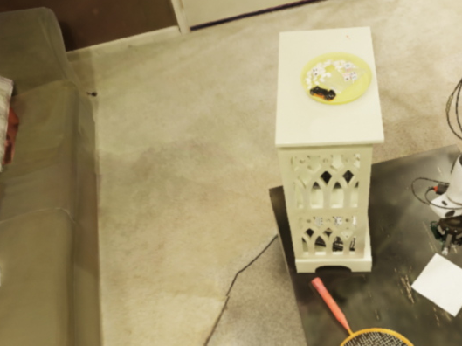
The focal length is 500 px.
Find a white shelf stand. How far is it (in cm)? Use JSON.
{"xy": [320, 144], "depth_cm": 121.3}
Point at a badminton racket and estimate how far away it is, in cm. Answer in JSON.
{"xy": [316, 281], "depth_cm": 174.5}
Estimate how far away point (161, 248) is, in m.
2.372
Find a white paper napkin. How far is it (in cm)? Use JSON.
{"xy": [448, 293], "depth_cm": 170.2}
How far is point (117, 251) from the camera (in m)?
2.391
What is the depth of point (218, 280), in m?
2.243
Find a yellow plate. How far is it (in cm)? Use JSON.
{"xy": [354, 95], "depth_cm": 127.9}
